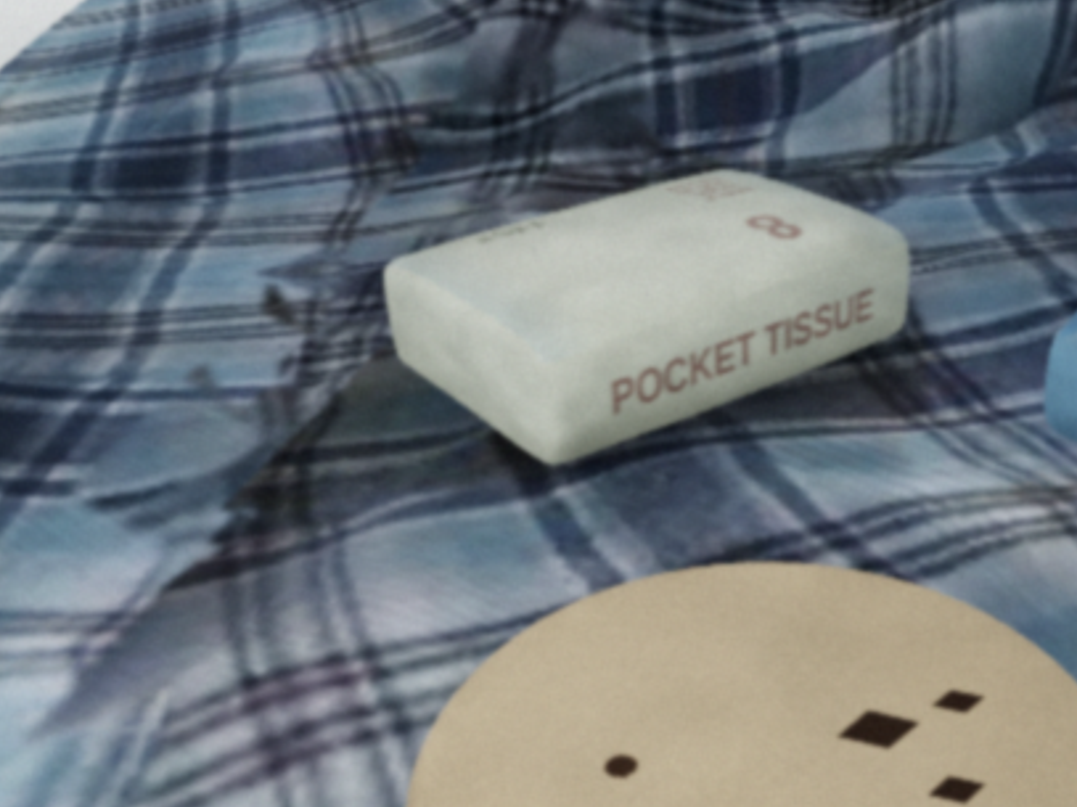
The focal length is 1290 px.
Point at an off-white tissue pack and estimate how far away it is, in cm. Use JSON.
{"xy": [588, 300], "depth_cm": 18.9}
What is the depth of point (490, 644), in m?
0.153
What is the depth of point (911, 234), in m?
0.265
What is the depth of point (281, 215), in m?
0.286
